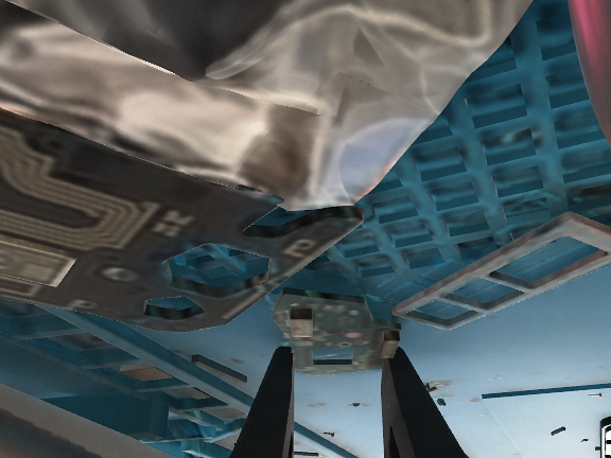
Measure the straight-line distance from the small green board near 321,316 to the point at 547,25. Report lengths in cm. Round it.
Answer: around 6 centimetres
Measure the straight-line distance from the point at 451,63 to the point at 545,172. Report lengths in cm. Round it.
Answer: around 3 centimetres
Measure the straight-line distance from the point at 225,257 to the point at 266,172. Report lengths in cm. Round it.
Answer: around 3 centimetres
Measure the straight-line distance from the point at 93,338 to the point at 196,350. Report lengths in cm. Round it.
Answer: around 2 centimetres
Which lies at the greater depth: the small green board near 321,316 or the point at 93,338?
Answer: the point at 93,338
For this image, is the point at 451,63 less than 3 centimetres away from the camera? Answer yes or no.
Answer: no
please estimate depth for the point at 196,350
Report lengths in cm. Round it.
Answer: around 14 centimetres
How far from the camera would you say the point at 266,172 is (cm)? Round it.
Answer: around 8 centimetres
